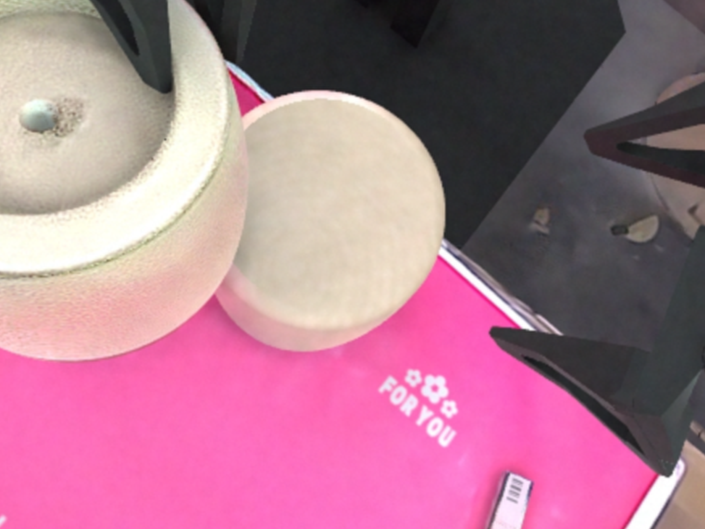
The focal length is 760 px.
Which is further into the scene, the spot at (688, 223) or the pale cylinder at (13, 79)?
the spot at (688, 223)

Would the spot at (208, 379) be farther from the viewpoint than the spot at (307, 87)? Yes or no?
no

What's farther from the viewpoint: the spot at (225, 410) or the spot at (546, 281)?
the spot at (546, 281)

depth from camera for the spot at (415, 481)
around 51.8 cm

How far is the spot at (304, 363) from me, looking through this camera?
around 52.6 cm

Not the pixel distance, the real one: how far is the pale cylinder at (13, 79) from the spot at (208, 379)?
around 27.6 cm

